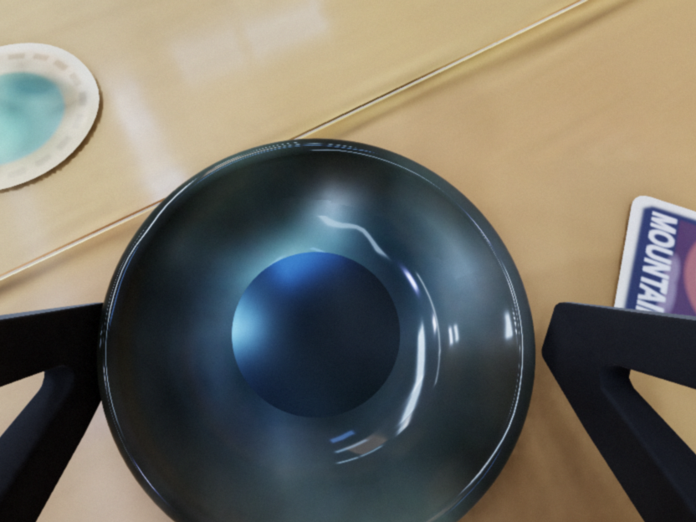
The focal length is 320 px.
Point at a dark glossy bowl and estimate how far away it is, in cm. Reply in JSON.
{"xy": [279, 314], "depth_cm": 8.6}
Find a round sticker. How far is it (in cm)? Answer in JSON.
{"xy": [18, 122], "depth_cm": 11.6}
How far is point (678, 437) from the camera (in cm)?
5.3
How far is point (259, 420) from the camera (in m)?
0.080
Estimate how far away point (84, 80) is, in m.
0.120
